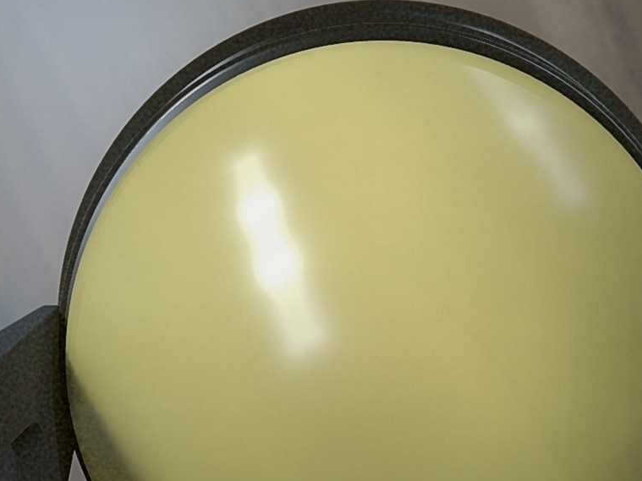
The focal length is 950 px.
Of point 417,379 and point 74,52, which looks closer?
point 417,379

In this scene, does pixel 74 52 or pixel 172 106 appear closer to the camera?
pixel 172 106

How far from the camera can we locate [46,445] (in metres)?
0.111

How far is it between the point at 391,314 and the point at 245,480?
2.4cm

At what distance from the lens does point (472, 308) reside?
0.322 feet

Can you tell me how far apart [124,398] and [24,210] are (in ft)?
0.320

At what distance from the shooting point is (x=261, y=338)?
100mm

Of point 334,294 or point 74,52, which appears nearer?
point 334,294

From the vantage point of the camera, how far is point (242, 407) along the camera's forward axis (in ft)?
0.332

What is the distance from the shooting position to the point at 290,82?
0.103 metres

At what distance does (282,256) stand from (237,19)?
0.322 ft

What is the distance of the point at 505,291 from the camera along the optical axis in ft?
0.323

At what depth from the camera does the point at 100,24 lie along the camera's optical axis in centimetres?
18.8

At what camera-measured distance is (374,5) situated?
0.402ft

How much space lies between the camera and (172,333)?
10.3 cm

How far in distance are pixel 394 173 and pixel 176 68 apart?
0.326 ft

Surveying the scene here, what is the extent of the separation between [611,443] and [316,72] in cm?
5.1

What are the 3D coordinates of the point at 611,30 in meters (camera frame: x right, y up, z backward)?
(0.057, 0.041, -0.182)

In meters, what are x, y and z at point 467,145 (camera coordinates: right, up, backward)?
(0.016, 0.010, -0.100)

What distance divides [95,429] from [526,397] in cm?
4.8

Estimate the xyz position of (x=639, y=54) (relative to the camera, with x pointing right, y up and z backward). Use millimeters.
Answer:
(62, 36, -182)
